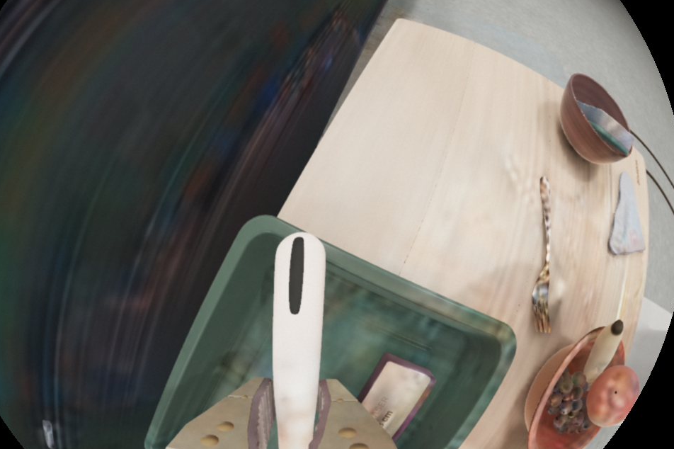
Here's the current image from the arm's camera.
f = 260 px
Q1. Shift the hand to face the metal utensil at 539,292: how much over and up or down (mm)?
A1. 272 millimetres to the right, 27 millimetres up

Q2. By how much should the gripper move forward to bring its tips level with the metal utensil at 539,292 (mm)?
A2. 71 millimetres

